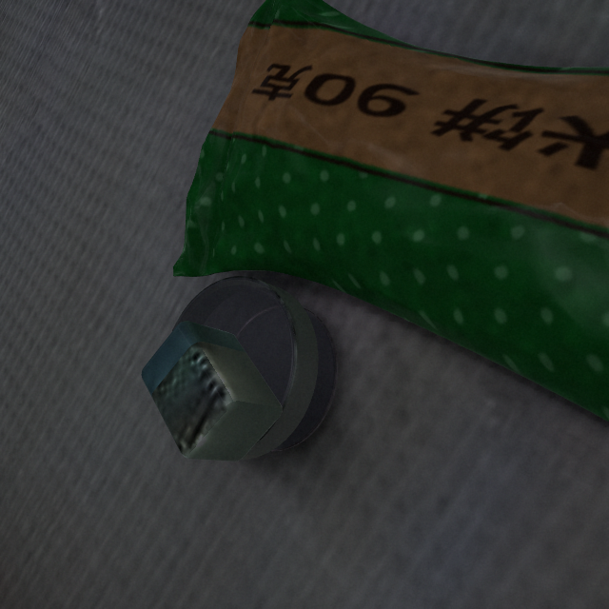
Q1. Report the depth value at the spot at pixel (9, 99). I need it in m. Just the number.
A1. 0.411

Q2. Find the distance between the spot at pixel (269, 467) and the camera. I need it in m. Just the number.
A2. 0.227

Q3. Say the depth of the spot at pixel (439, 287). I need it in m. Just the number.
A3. 0.170

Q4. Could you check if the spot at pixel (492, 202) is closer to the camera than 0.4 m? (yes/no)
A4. Yes.

